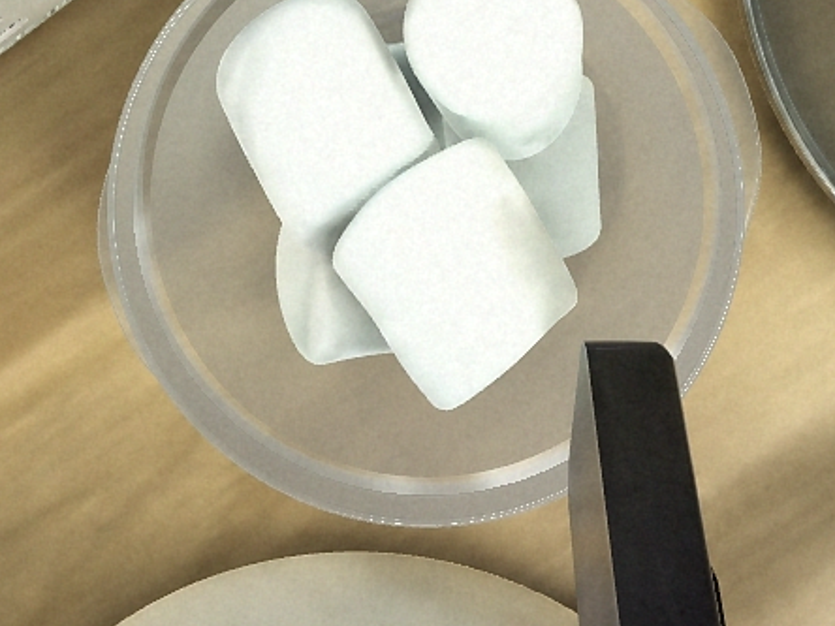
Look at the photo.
how much to nudge the hand left or right for the marshmallow at (482, 299)
right 2.1 cm
How far to the side of the end effector does the spot at pixel (461, 51) lie?
right 1.8 cm
Which way is the spot at pixel (279, 277) from the gripper, left or right?
left
Would moving the gripper 3 cm in its pointing direction leave it still before the marshmallow at (482, 299)?
yep
